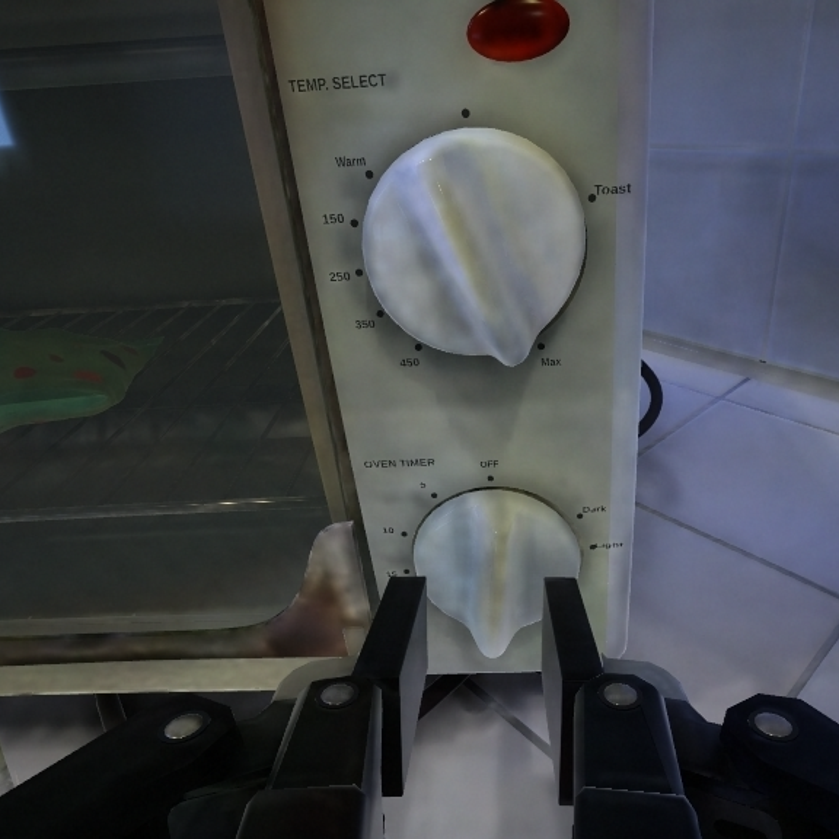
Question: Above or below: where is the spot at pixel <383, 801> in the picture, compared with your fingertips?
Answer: below

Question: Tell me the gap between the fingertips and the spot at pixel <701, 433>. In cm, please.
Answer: 22.3 cm

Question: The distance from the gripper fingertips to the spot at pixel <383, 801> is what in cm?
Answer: 7.6 cm

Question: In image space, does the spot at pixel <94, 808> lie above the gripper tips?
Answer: no

